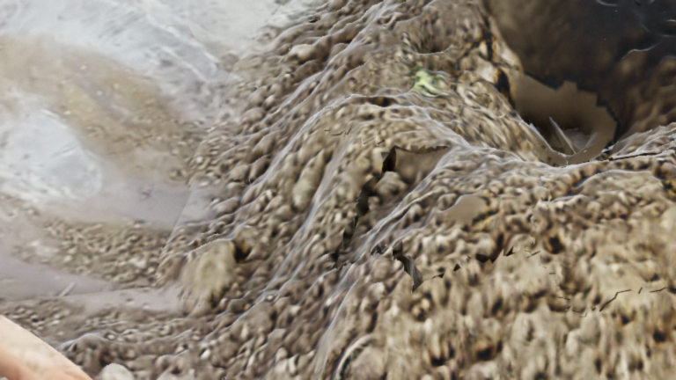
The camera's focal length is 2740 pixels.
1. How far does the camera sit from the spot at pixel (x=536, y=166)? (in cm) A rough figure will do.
67 cm.
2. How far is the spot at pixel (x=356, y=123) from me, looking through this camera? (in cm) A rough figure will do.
70 cm.
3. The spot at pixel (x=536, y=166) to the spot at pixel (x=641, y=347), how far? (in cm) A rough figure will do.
6 cm.
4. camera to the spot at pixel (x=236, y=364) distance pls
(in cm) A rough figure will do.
67 cm.
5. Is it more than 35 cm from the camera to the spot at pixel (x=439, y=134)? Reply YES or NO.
YES.
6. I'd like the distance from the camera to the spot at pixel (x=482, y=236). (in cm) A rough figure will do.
65 cm.
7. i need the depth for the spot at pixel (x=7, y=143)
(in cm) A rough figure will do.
76 cm.
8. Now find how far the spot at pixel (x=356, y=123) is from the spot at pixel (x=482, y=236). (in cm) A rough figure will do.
6 cm.
